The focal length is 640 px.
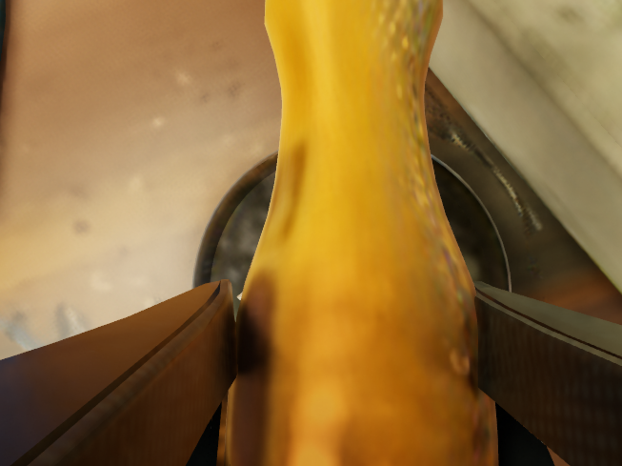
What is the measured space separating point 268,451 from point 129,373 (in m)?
0.028

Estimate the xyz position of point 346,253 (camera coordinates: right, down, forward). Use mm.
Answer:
(3, 2, 63)

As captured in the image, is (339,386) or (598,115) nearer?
(339,386)

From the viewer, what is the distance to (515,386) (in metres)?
0.055

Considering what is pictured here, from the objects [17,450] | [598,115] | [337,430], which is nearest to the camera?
[17,450]

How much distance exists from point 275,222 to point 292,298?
0.42 inches

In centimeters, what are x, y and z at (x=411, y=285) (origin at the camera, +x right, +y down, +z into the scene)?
(1.0, 0.5, 6.2)

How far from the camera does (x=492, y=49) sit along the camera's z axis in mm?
122

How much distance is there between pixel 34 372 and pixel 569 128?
0.108m

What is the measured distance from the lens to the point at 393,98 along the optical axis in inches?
2.79

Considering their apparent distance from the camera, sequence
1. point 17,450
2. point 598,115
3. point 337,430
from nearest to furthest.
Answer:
point 17,450, point 337,430, point 598,115

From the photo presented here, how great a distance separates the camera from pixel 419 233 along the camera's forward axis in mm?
66

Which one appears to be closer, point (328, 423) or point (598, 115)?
point (328, 423)

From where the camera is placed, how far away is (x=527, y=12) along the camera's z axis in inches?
4.53

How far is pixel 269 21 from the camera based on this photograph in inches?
3.04

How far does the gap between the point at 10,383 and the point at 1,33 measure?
0.140m

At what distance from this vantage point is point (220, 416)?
0.070 metres

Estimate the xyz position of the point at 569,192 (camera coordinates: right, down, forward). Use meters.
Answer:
(0.054, -0.008, 0.136)

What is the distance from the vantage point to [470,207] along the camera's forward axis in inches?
5.39

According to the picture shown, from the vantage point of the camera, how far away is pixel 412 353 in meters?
0.060

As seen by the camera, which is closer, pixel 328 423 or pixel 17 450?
pixel 17 450

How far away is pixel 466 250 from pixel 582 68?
0.143 feet
